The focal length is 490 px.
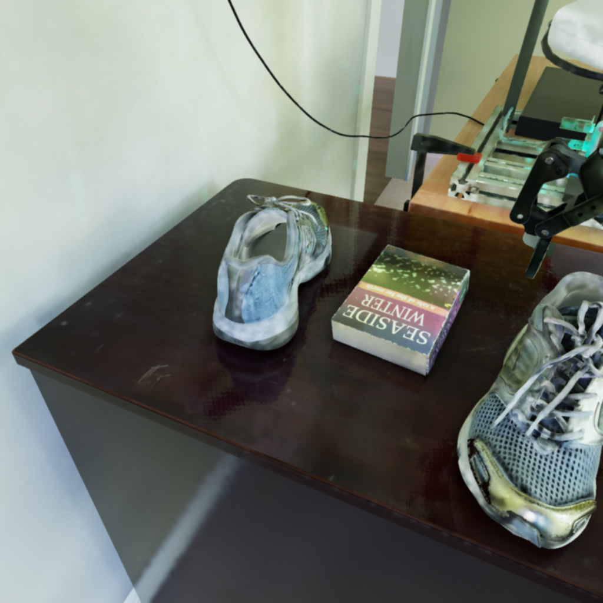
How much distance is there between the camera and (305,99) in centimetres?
118.0

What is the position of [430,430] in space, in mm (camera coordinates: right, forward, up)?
(117, 444, -117)

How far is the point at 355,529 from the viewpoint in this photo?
432mm

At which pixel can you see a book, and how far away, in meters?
[397, 307], 0.535 meters

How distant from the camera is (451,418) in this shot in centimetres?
45.5

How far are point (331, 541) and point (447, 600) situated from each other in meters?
0.113

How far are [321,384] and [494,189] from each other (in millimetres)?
504

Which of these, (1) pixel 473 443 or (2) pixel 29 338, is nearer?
(1) pixel 473 443

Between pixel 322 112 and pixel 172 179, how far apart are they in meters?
0.661

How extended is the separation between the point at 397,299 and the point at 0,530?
584 mm

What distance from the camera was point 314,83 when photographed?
1.209m

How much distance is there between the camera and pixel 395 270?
587 mm

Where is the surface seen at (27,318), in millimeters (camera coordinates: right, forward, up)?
(-329, 588, -21)

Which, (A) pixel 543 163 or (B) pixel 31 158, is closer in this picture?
(A) pixel 543 163

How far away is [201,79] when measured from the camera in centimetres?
78.5

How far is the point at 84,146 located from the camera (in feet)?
1.978

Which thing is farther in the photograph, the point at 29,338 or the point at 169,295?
the point at 169,295

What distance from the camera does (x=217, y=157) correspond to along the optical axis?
88.6 cm

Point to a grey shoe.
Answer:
(541, 487)
